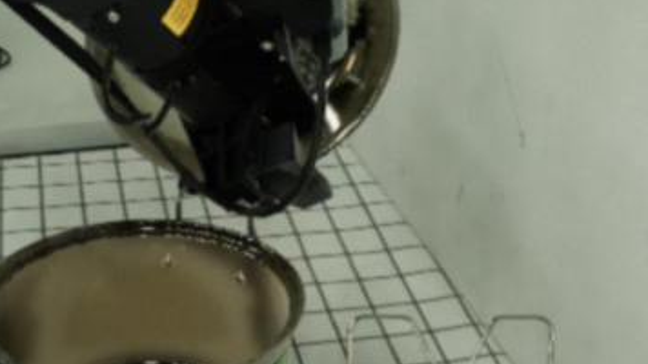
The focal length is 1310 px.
Compute the norm of the vector from the surface at column 501, row 343 to the surface at column 408, row 124. Measure in centimeters.
26.4 centimetres
How far away does the surface at column 308, row 286 sit from the point where this was shot, in centimeters?
117.2 centimetres
Can you tell how far the surface at column 534, row 40 is from the camera, in centimeters?
97.3 centimetres
The surface at column 534, row 40 is how far from the surface at column 514, row 113, in centimeters?
7.1 centimetres
distance from the surface at column 308, row 286 to the surface at column 222, row 321, in centimeters?
16.7 centimetres
Estimate the camera's range to the surface at column 514, row 113. Measure in centimeters.
102.1 centimetres
Are the camera and the surface at column 501, row 343 separated by more than 60 centimetres?
yep
